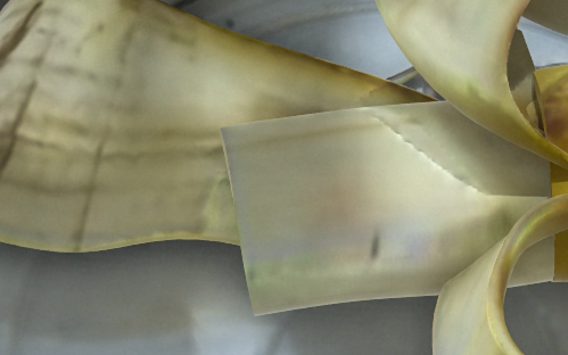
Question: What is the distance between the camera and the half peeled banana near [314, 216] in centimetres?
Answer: 45.9 cm.

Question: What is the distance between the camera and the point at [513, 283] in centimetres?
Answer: 46.9 cm.

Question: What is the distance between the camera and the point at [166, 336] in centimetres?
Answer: 49.3 cm.

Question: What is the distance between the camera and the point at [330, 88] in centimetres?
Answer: 49.1 cm.

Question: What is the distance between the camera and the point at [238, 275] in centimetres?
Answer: 49.6 cm.

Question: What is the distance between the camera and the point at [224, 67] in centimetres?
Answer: 49.3 cm.

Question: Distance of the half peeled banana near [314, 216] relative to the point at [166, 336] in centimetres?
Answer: 4.8 cm.

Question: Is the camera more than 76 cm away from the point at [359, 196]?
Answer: Nope.

